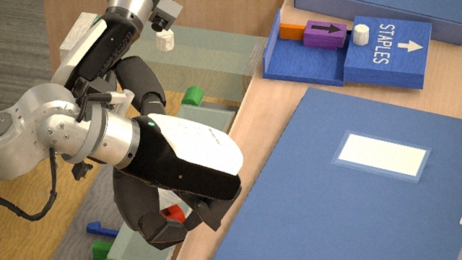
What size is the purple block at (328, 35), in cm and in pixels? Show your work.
Actual size ~ 5.3 cm
Opposite edges: (303, 33), (345, 37)
Size in the image = sqrt((345 - 303)**2 + (37 - 33)**2) = 42 px
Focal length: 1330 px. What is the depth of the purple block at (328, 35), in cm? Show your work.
Distance = focal length * actual size / size in the image = 1330 * 5.3 / 42 = 167.8 cm
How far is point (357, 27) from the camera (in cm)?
163.5
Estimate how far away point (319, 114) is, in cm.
152.6
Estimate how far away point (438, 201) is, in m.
1.404
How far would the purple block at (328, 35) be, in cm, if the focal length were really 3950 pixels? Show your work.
Distance = focal length * actual size / size in the image = 3950 * 5.3 / 42 = 498.5 cm
